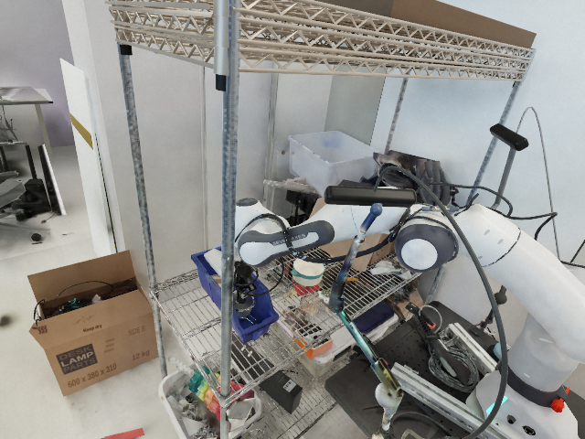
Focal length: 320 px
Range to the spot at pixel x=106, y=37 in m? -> 1.298 metres
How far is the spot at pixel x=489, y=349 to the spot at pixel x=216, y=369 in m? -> 1.077 metres
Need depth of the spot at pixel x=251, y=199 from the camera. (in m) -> 0.911 metres
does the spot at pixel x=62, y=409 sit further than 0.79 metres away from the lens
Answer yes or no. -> yes
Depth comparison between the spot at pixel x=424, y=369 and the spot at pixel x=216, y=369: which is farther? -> the spot at pixel x=216, y=369
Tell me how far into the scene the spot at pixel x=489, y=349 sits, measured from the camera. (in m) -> 1.016 metres
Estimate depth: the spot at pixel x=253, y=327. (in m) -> 0.975 metres
